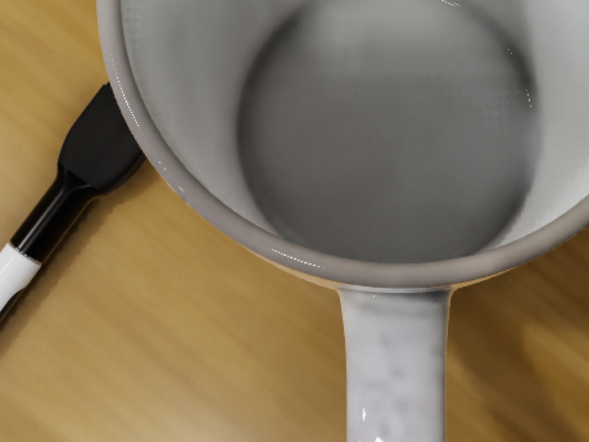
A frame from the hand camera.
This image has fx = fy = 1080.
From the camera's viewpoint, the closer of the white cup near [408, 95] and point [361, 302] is point [361, 302].
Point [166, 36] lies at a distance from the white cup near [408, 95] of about 9 cm.
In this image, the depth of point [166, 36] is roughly 20 cm.
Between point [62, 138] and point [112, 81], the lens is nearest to point [112, 81].
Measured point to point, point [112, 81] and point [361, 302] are 5 cm apart.
